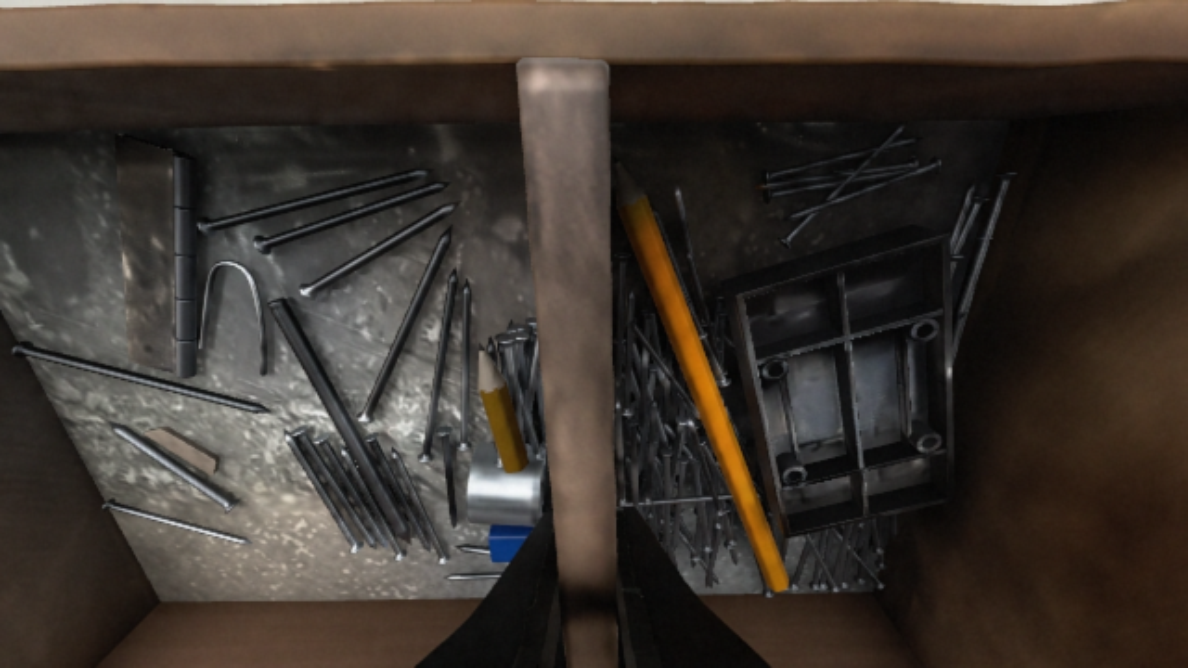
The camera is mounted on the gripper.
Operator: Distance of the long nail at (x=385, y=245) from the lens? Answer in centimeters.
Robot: 11.0 centimeters.
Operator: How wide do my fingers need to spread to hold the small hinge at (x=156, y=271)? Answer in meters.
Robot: 0.018 meters.
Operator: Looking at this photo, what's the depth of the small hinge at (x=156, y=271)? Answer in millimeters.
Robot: 113 millimeters.
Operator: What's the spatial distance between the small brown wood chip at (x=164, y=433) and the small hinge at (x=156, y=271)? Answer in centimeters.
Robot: 5.2 centimeters.
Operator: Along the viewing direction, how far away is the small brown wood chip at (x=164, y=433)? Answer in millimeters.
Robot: 132 millimeters.
